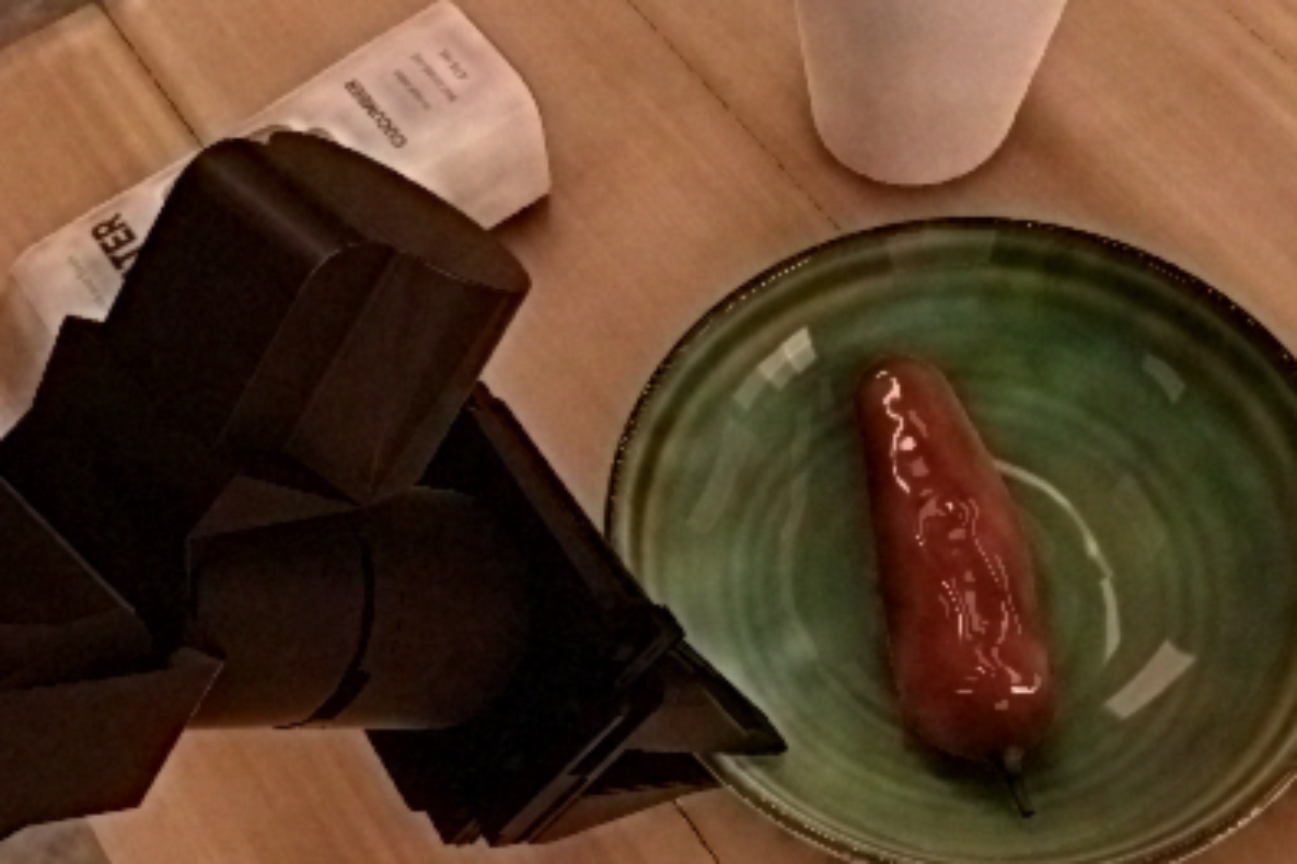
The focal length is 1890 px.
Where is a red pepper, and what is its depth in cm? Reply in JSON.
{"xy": [957, 665], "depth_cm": 49.3}
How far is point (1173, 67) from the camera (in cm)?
62.4
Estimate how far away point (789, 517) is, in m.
0.55
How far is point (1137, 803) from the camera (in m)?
0.49
